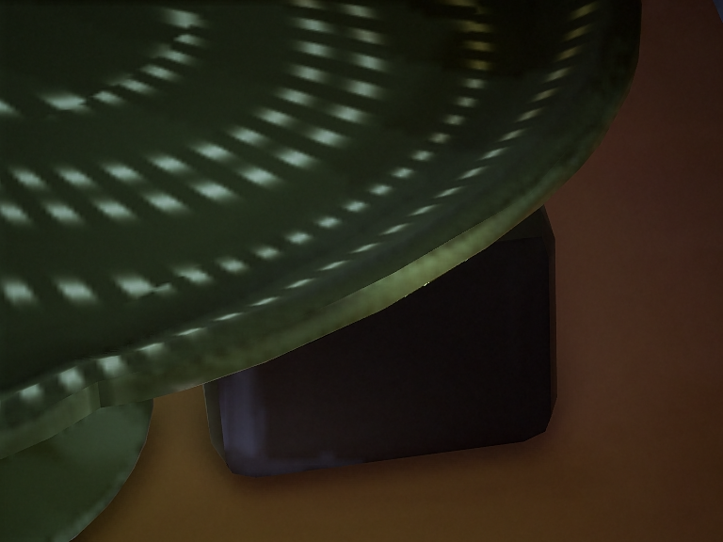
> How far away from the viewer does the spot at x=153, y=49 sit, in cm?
Roughly 48.5 centimeters from the viewpoint.
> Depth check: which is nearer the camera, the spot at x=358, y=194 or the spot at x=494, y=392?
The spot at x=358, y=194 is nearer the lens.
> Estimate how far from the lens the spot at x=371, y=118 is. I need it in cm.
About 47.0 centimeters.
